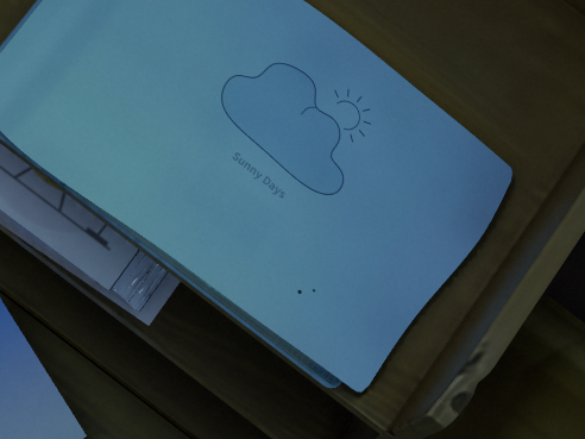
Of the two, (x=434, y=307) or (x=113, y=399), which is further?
(x=113, y=399)

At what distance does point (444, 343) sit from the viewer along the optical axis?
0.691 metres

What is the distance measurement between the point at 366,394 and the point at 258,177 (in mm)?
117

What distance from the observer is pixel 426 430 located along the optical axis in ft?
2.060

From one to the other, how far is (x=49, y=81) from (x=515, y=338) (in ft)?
1.638

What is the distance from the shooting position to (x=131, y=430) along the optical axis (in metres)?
0.977

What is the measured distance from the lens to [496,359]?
608 millimetres

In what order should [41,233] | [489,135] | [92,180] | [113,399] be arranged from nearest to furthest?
[92,180] < [489,135] < [41,233] < [113,399]

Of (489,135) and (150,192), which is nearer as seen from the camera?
(150,192)

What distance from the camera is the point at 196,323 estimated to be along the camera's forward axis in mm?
832

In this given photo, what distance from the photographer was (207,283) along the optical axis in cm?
66.4

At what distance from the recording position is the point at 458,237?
696 millimetres

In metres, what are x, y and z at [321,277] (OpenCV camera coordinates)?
(0.014, 0.028, 0.675)

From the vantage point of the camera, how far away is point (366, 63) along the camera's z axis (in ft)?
2.319

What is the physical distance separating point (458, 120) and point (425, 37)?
0.159 feet

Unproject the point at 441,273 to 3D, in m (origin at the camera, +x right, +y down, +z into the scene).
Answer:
(0.074, 0.026, 0.690)

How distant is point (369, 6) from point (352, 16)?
1.1 cm
